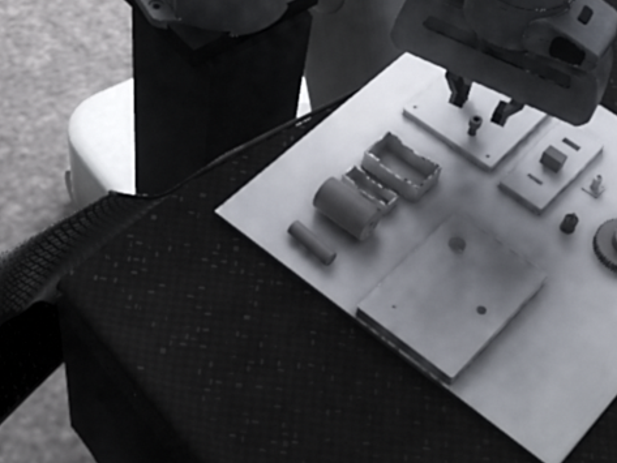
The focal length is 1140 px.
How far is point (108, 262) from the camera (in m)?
1.027
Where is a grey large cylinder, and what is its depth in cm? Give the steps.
Position in the image: (346, 214)
Opposite edges: (318, 188), (375, 228)
Apparent size = √((375 − 318)² + (228 − 188)²) = 70 px
Actual size ≈ 6.5 cm
Depth = focal length × actual size ÷ apparent size = 1140 × 6.5 ÷ 70 = 105.9 cm
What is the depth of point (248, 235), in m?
1.047
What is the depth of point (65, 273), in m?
1.035
